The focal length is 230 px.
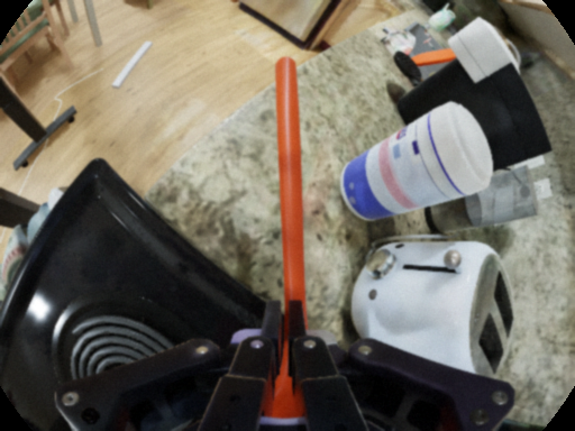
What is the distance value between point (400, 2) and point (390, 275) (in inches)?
71.42

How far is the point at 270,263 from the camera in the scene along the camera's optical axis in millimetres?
292

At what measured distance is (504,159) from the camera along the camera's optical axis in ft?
0.950

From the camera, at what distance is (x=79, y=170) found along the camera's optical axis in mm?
853

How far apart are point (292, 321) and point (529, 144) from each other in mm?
483

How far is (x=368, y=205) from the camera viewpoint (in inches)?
12.25

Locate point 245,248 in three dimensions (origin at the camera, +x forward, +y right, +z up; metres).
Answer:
(0.284, -0.053, -0.042)

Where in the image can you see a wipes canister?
(454, 159)

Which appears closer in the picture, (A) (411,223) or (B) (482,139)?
(B) (482,139)

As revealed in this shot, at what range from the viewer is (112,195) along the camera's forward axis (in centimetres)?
18.0

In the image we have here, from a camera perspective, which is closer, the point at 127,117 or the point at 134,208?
the point at 134,208

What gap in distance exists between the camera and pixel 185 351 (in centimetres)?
6.2

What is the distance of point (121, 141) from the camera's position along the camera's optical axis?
3.180 feet

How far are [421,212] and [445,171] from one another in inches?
10.55

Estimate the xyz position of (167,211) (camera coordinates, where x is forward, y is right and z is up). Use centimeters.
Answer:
(25.7, -14.7, 0.5)

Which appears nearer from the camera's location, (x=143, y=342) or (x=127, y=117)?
(x=143, y=342)

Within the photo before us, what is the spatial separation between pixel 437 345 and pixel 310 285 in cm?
18.4

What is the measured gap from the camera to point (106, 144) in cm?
93.2
